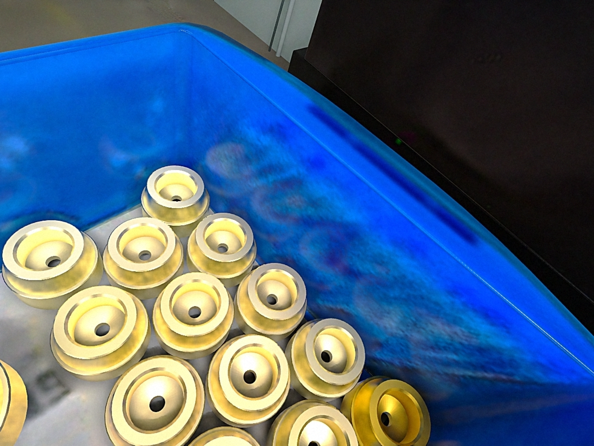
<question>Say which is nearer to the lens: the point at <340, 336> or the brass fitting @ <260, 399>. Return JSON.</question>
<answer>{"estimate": "brass fitting @ <260, 399>"}</answer>
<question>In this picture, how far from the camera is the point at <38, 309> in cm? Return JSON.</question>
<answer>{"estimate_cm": 16.8}</answer>
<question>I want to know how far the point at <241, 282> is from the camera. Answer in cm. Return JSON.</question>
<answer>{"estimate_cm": 19.0}</answer>
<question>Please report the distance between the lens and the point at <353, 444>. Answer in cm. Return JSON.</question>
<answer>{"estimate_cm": 14.8}</answer>
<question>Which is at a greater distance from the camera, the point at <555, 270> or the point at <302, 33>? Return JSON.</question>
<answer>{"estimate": "point at <302, 33>"}</answer>
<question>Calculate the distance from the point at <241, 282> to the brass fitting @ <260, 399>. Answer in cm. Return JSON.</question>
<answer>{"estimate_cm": 6.2}</answer>
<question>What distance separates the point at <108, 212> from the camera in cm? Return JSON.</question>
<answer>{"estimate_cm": 20.7}</answer>
